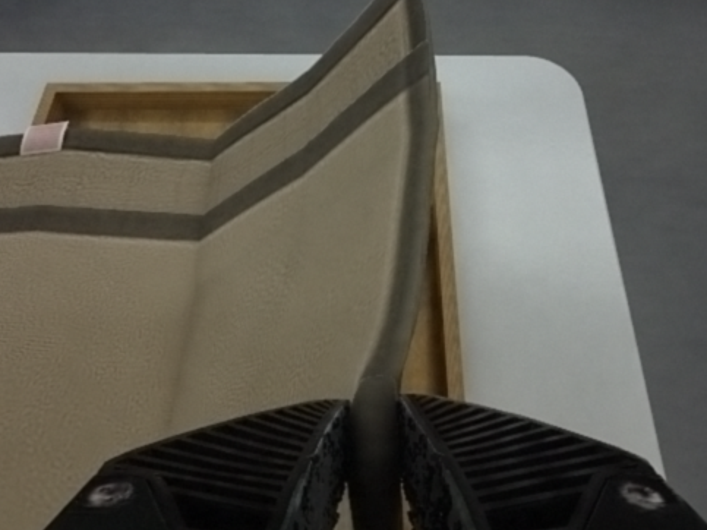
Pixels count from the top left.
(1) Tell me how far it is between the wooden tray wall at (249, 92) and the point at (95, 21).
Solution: Roughly 155.3 centimetres in a straight line.
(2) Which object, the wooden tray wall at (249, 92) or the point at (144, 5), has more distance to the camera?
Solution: I'd go with the point at (144, 5).
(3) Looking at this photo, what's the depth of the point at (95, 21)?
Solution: 164.5 centimetres, roughly.
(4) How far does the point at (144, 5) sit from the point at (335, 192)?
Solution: I get 172.6 centimetres.
